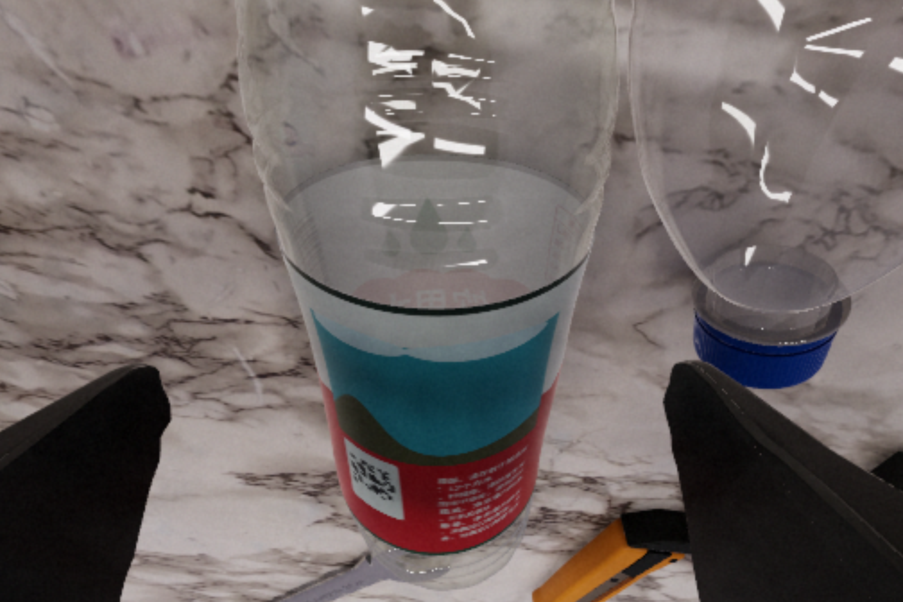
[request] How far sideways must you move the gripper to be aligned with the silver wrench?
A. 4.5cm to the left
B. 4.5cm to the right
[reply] A
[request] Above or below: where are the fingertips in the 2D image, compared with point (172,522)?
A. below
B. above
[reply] B
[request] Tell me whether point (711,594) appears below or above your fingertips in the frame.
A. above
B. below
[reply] B
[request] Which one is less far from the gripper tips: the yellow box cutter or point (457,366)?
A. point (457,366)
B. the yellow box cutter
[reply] A
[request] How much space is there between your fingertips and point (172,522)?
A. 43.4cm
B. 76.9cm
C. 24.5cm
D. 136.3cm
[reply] C
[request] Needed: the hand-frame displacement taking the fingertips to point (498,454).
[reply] 1.5cm to the right, then 1.7cm down, then 2.0cm forward
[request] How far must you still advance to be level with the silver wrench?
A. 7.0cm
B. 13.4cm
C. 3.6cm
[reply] B
